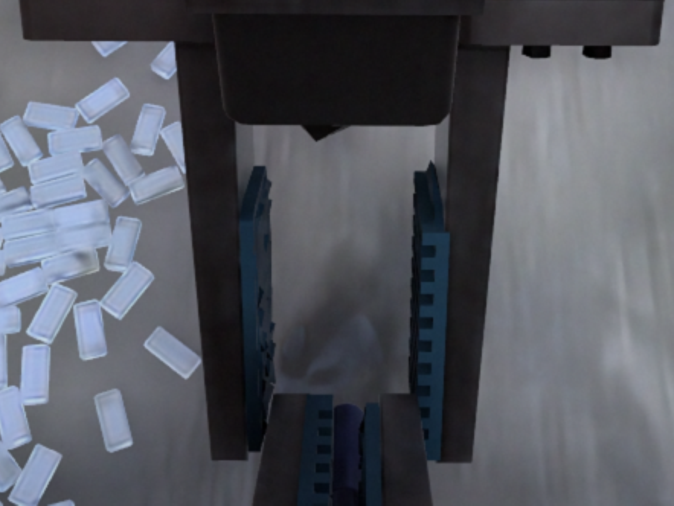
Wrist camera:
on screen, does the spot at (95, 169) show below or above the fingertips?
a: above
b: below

a: above

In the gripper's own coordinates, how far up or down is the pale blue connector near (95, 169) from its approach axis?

0.4 inches up.

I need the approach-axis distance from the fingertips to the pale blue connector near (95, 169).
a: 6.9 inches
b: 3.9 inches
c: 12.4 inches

b: 3.9 inches

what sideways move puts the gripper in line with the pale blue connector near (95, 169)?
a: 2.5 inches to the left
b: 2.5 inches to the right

a: 2.5 inches to the left

